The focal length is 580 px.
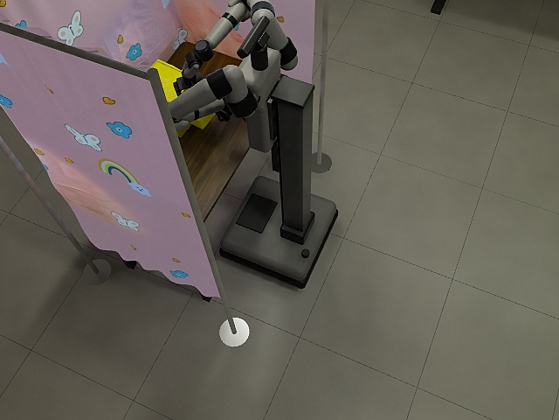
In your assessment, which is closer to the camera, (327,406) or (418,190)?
(327,406)

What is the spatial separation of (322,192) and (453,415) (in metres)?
1.335

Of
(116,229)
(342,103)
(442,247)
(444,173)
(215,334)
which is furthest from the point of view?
(342,103)

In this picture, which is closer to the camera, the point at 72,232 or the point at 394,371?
the point at 394,371

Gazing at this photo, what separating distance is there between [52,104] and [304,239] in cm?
142.9

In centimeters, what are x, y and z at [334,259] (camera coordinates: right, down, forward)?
(29.4, 26.2, 307.5)

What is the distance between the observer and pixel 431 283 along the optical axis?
117.73 inches

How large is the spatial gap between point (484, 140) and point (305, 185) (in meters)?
1.462

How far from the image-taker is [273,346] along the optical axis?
2852 mm

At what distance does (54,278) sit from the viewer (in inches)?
120.97

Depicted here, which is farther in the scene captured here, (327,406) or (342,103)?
(342,103)

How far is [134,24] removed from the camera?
2.484 m

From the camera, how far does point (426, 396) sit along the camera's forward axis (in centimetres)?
270.8

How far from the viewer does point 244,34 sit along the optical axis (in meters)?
2.680

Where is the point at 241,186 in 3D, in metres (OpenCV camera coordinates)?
(-0.218, -0.133, 3.324)

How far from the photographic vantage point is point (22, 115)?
1.953 m

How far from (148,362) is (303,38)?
5.565 ft

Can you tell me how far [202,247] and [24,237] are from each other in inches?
59.02

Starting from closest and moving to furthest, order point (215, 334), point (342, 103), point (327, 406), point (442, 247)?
point (327, 406)
point (215, 334)
point (442, 247)
point (342, 103)

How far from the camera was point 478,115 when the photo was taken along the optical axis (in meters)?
3.525

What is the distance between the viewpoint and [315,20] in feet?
13.063

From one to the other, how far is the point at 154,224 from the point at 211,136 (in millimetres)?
546

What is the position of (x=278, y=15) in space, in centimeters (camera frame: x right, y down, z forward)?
(-0.6, -84.0, 250.3)
